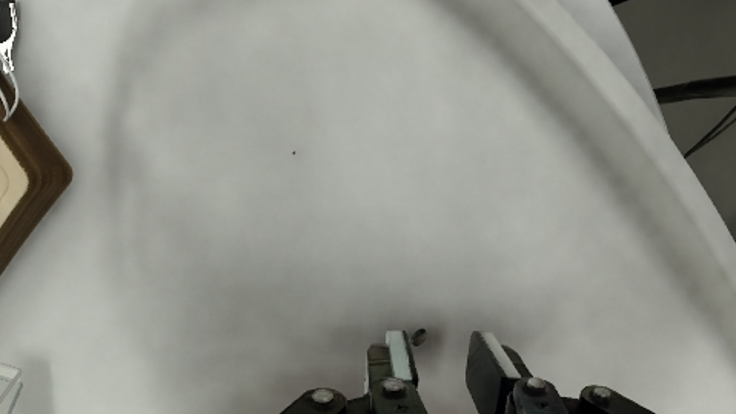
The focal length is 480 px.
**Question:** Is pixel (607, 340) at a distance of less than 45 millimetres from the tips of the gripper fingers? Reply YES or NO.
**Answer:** NO

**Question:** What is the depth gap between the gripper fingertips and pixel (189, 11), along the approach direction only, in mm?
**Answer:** The fingertips would draw level with pixel (189, 11) after a forward move of 17 millimetres.

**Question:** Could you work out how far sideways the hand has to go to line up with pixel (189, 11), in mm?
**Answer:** The lateral offset of pixel (189, 11) from the gripper fingertips is 88 millimetres to the left.

